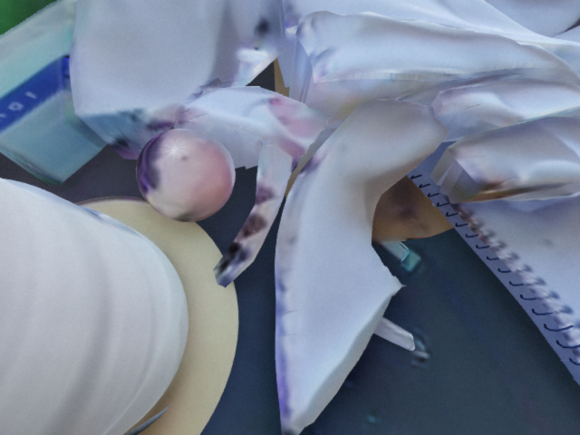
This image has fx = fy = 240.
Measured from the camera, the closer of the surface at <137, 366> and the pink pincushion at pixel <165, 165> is the surface at <137, 366>.
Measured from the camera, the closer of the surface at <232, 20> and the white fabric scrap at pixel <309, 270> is the white fabric scrap at pixel <309, 270>.
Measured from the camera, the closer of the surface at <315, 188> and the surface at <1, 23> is the surface at <315, 188>.
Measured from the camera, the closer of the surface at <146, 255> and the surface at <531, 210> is the surface at <146, 255>.
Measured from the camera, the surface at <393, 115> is 10.0 cm away.
